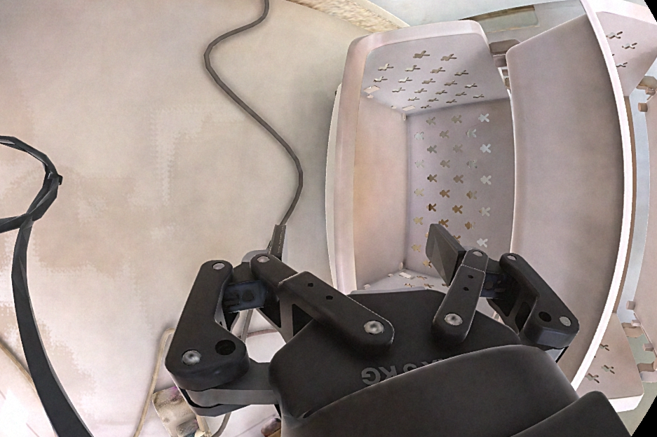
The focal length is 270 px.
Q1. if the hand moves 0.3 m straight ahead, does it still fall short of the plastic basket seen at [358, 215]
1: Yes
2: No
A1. 2: No

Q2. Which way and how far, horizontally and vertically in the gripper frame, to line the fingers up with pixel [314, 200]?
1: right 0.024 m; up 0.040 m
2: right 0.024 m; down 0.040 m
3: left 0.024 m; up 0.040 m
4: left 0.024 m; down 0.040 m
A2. 4: left 0.024 m; down 0.040 m

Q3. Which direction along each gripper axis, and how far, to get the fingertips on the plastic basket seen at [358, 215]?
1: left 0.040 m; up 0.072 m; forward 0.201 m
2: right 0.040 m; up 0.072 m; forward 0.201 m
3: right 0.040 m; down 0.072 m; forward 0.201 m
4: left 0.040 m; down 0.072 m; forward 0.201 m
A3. 3: right 0.040 m; down 0.072 m; forward 0.201 m

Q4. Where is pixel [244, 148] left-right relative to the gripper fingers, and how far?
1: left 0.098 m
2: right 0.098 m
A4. 1: left 0.098 m

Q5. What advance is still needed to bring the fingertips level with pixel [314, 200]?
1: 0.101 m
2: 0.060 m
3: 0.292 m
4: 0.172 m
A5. 4: 0.172 m

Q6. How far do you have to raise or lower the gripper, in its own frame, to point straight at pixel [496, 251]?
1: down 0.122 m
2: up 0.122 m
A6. 1: down 0.122 m

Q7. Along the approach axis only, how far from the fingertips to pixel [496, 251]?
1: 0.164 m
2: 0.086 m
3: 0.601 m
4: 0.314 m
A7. 1: 0.164 m

